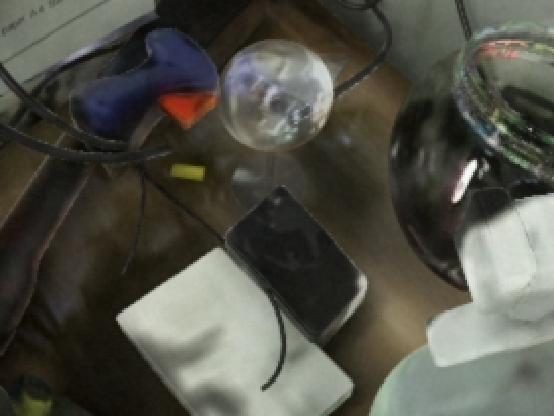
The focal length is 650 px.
In this image, the depth of point <63, 246> is roughly 420mm.
The range offset of point <80, 169> beyond the clear sphere at <258, 88> is 76mm.
Seen from the camera, point <65, 201> lies at a depth of 412mm.
In camera coordinates, point <63, 205> has a depth of 410mm.
Relative to the camera, point <128, 327> sits at a depth of 365mm.
From the lens, point <404, 313> is about 404mm away.
